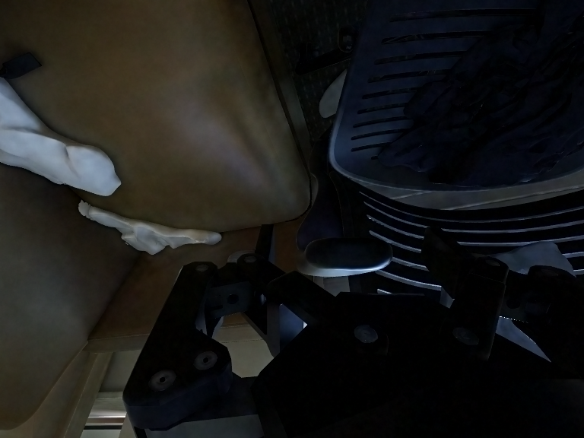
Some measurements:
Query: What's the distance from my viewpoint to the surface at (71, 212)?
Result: 0.62m
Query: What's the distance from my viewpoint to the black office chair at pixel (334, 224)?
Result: 0.36m
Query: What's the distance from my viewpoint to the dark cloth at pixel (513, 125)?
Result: 0.41m
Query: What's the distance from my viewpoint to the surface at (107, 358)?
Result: 0.90m
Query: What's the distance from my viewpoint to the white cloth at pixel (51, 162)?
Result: 0.49m
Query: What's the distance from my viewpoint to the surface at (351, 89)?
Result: 0.41m
